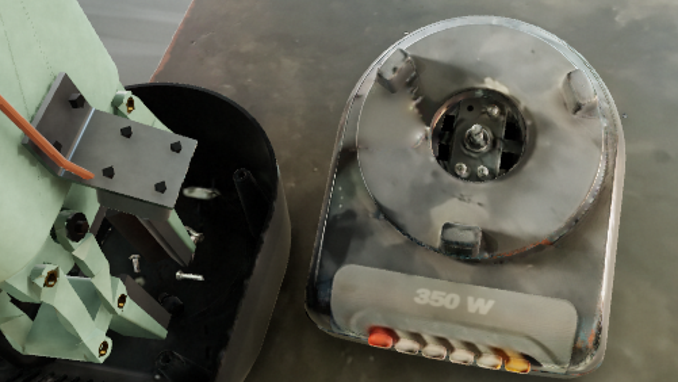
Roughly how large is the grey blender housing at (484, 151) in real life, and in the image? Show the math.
Real size ≈ 16.2 cm
Edges: (447, 361), (509, 19)
Size in pixels = sqrt((509 - 447)^2 + (361 - 19)^2) = 348 px
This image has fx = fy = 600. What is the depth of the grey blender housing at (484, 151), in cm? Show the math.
Distance from the camera = focal length * real size / size in pixels = 600 * 16.2 / 348 = 27.9 cm
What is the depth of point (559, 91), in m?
0.274
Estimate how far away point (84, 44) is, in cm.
19.8
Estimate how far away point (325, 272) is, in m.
0.276
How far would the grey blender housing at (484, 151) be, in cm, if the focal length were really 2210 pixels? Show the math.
Distance from the camera = focal length * real size / size in pixels = 2210 * 16.2 / 348 = 102.9 cm
